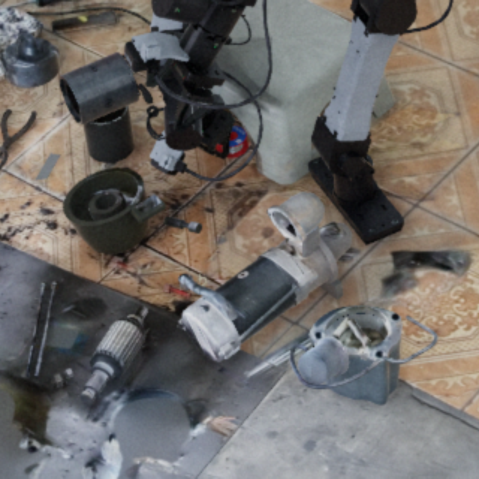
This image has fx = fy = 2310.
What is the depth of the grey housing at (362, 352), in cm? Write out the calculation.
True span ≈ 13.5 cm
Edge pixels: (350, 398), (374, 307)
Apparent span = sqrt((374 - 350)^2 + (398 - 307)^2) = 94 px
Distance from the camera = focal length * true span / apparent span = 2310 * 13.5 / 94 = 331.8 cm
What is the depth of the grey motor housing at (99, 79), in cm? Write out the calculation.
True span ≈ 8.5 cm
Edge pixels: (92, 61), (113, 111)
Apparent span = sqrt((113 - 92)^2 + (111 - 61)^2) = 54 px
Distance from the camera = focal length * true span / apparent span = 2310 * 8.5 / 54 = 363.6 cm
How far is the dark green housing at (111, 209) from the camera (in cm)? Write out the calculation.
True span ≈ 12.8 cm
Edge pixels: (81, 237), (143, 181)
Apparent span = sqrt((143 - 81)^2 + (237 - 181)^2) = 84 px
Distance from the camera = focal length * true span / apparent span = 2310 * 12.8 / 84 = 352.0 cm
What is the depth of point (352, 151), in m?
3.475
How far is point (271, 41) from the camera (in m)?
3.665
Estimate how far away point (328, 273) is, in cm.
341.9
